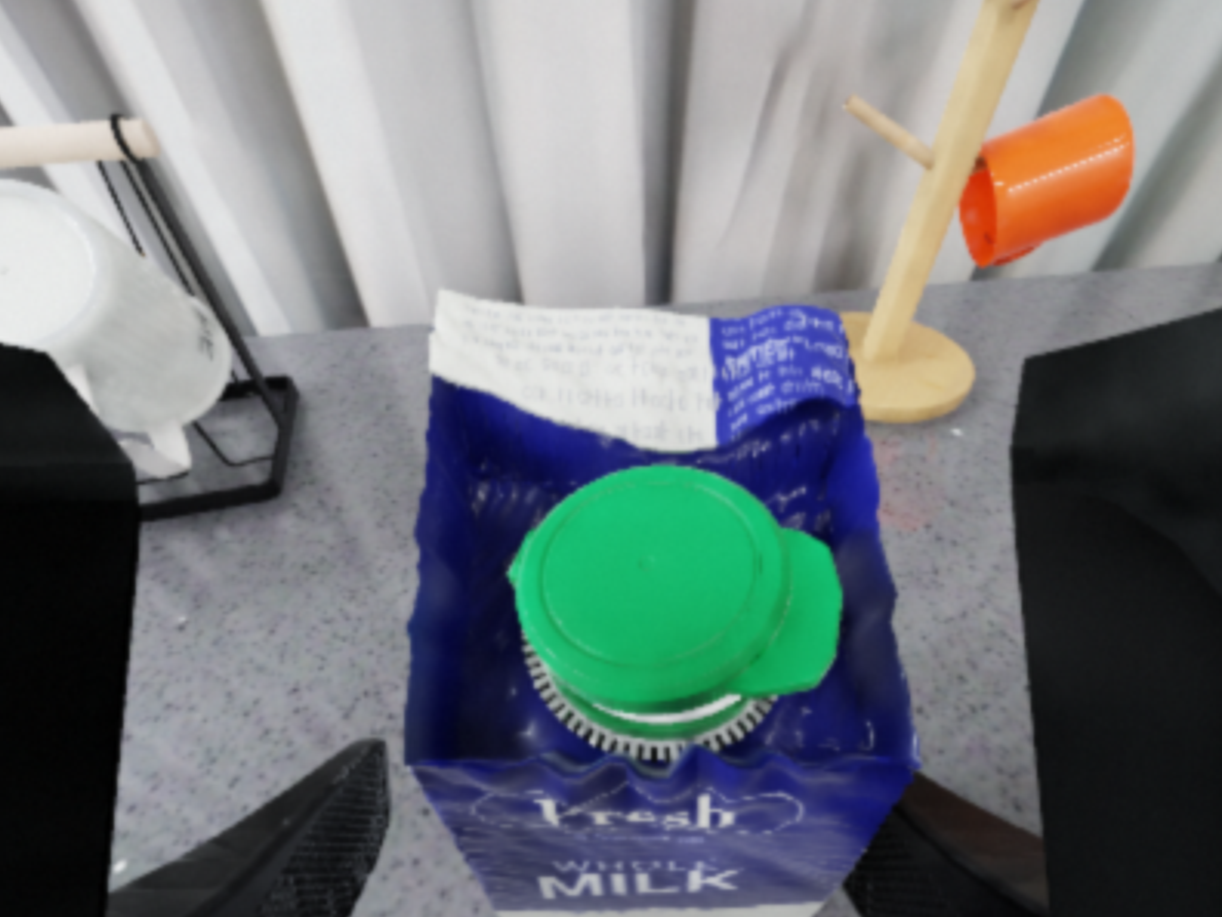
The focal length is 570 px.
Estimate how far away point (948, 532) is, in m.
0.324
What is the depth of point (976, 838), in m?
0.087
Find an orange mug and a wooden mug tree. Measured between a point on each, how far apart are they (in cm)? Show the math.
Orange mug: at (1087, 152), depth ~ 30.8 cm
Wooden mug tree: at (936, 372), depth ~ 40.8 cm
Gap in the image plane ~ 9.1 cm
Depth gap = 40.8 - 30.8 = 10.0 cm
Distance = sqrt(gap in the image plane**2 + depth gap**2) = sqrt(9.1**2 + 10.0**2) = 13.5 cm
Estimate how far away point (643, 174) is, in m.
0.447
